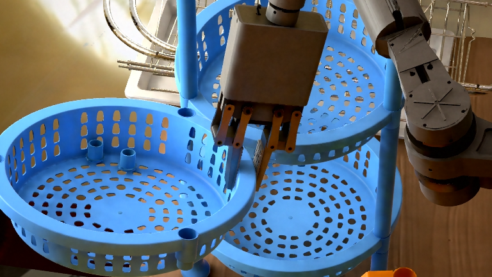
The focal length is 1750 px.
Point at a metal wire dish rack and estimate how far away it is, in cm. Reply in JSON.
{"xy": [466, 11], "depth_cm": 255.1}
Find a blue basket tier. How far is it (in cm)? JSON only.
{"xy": [203, 238], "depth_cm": 181.7}
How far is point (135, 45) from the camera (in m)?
2.47
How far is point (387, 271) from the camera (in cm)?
170.1
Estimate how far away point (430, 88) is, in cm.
161.3
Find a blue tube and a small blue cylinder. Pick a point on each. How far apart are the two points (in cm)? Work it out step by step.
Blue tube: pixel (189, 85), depth ~ 206.9 cm
Small blue cylinder: pixel (93, 154), depth ~ 201.2 cm
Gap in the image plane ~ 13.5 cm
Depth gap = 206.9 - 201.2 = 5.7 cm
Total distance = sqrt(gap in the image plane**2 + depth gap**2) = sqrt(13.5**2 + 5.7**2) = 14.7 cm
